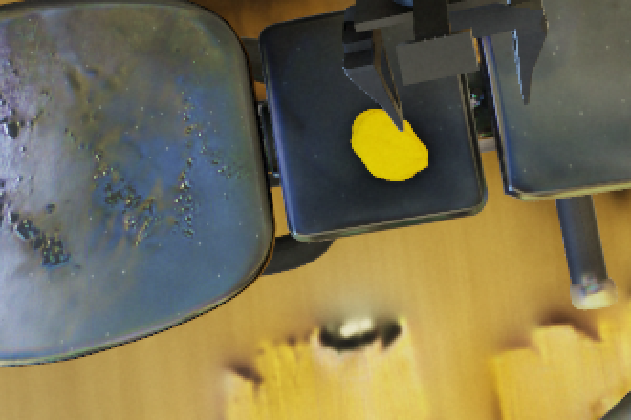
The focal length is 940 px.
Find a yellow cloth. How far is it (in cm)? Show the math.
Position in the image: (400, 147)
Opposite edges: (363, 110), (409, 177)
Apparent span = √((409 - 363)² + (177 - 110)²) = 81 px
Real span ≈ 8.4 cm
Depth = focal length · real span / apparent span = 940 · 8.4 / 81 = 97.5 cm
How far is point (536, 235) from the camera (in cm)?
143.2
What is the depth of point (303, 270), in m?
1.430
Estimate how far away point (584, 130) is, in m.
0.979
